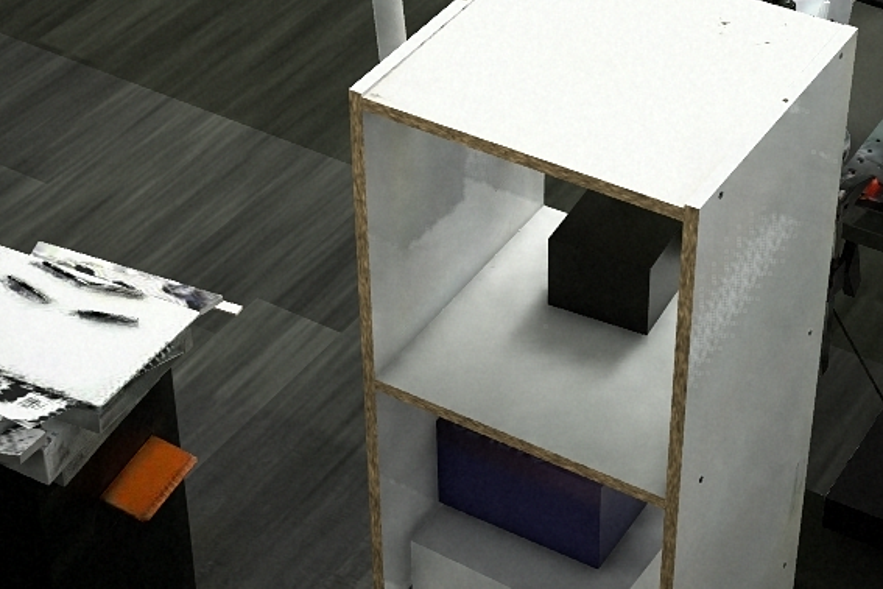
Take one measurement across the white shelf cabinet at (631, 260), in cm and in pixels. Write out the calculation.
Physical span ≈ 42.1 cm
Endpoints: (356, 260), (831, 260)
Span in the image = 831 − 356 = 475 px
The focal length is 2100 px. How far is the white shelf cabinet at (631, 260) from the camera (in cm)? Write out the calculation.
Depth = focal length × physical span ÷ span in the image = 2100 × 42.1 ÷ 475 = 186.1 cm
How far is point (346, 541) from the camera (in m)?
3.184
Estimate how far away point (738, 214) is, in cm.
162.2
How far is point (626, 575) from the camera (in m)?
1.952
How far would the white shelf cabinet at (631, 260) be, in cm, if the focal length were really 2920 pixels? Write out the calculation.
Depth = focal length × physical span ÷ span in the image = 2920 × 42.1 ÷ 475 = 258.8 cm
